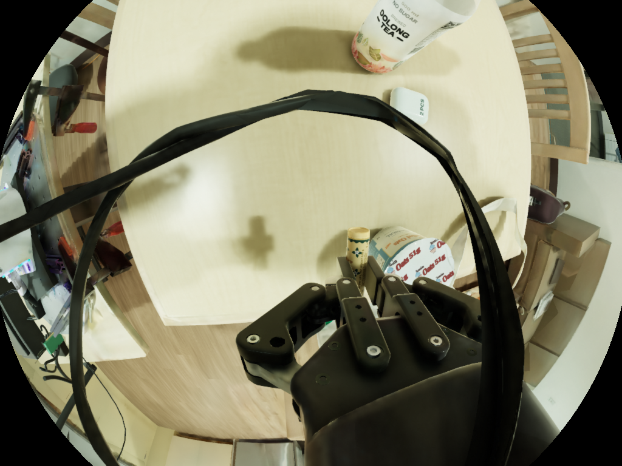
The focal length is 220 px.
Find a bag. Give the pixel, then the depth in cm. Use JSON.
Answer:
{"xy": [502, 202], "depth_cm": 27.1}

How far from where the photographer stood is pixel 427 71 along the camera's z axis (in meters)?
0.218

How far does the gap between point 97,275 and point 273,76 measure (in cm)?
40.5

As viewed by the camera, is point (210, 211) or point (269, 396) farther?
point (269, 396)

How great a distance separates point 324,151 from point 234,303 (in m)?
0.241

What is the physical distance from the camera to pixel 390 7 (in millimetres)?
99

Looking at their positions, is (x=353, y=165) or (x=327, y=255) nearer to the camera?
(x=353, y=165)

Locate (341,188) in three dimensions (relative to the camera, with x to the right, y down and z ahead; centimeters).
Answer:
(3.6, -5.4, 26.1)

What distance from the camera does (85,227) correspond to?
917 mm

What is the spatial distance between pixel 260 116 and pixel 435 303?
0.133m

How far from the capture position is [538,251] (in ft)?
3.193

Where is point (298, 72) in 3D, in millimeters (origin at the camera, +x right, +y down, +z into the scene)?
(-15, -189, 210)

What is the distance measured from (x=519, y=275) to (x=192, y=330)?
1.617 metres

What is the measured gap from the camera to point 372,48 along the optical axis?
163 mm

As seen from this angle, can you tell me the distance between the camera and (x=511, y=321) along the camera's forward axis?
1.7 centimetres

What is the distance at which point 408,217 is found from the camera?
0.924 feet

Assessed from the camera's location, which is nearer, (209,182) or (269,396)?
(209,182)

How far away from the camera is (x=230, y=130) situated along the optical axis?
0.066 m
